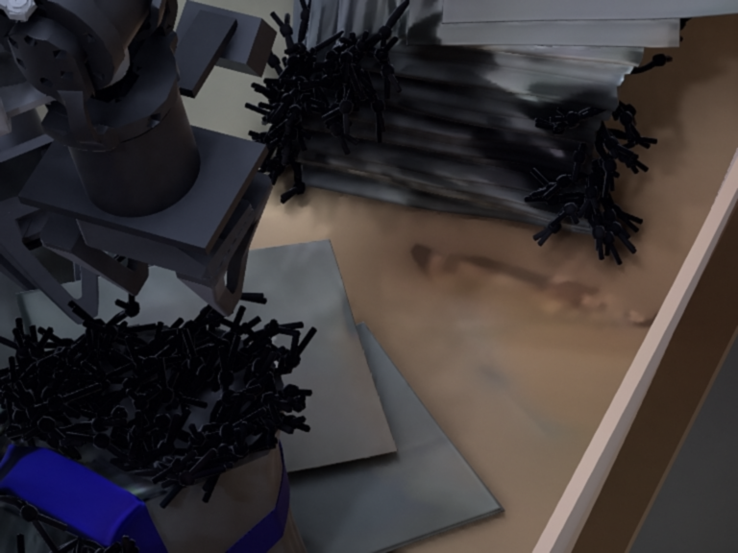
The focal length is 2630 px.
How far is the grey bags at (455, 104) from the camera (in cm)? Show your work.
Real size ≈ 24.0 cm
Opposite edges: (276, 72), (657, 141)
Size in the image = √((657 - 276)² + (141 - 72)²) = 387 px
Depth = focal length × real size / size in the image = 2630 × 24.0 / 387 = 163.1 cm
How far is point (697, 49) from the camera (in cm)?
174.5
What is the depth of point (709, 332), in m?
1.629
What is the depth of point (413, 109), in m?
1.616
